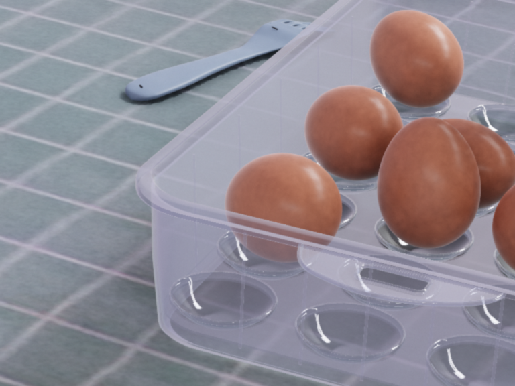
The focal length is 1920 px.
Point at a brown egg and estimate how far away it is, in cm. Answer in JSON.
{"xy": [416, 70], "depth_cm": 91.1}
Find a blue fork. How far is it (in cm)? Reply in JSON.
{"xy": [137, 90], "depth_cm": 94.5}
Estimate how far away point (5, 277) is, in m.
0.766
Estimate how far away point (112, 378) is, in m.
0.700
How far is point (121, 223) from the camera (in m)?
0.819
